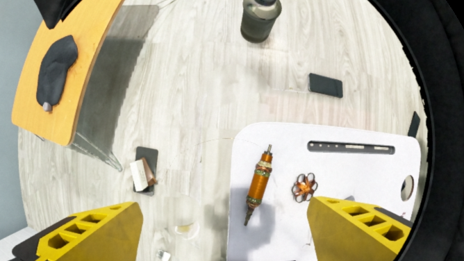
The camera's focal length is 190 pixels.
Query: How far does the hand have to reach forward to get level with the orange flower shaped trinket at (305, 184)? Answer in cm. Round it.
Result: about 20 cm
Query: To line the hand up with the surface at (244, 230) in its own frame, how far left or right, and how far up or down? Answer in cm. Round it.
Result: right 5 cm; down 24 cm
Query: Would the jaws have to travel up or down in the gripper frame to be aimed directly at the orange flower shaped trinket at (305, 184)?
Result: down
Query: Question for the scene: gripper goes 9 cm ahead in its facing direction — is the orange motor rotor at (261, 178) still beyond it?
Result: yep
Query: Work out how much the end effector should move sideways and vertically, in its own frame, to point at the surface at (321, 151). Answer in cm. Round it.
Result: right 20 cm; down 9 cm
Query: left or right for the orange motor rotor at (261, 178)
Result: right
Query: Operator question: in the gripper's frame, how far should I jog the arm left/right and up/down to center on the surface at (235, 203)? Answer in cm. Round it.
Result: right 2 cm; down 18 cm
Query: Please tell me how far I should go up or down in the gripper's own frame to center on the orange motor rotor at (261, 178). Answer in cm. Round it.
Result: down 12 cm
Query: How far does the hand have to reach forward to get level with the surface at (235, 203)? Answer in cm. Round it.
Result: about 20 cm
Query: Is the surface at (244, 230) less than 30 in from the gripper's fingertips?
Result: yep
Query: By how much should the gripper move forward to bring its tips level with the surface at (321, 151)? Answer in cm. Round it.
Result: about 24 cm
